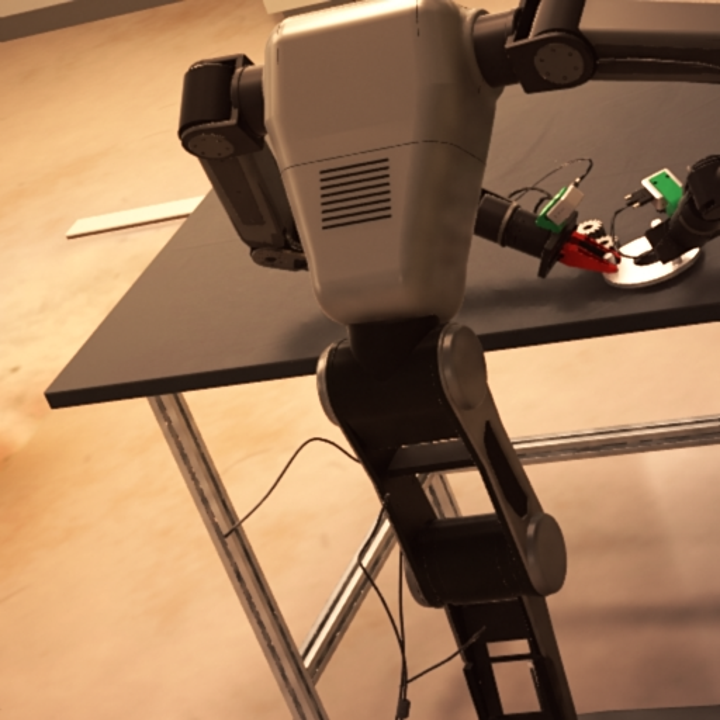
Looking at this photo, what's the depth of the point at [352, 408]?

Approx. 2.99 m

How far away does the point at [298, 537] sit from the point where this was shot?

Approx. 4.98 m

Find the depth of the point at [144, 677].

Approx. 4.72 m

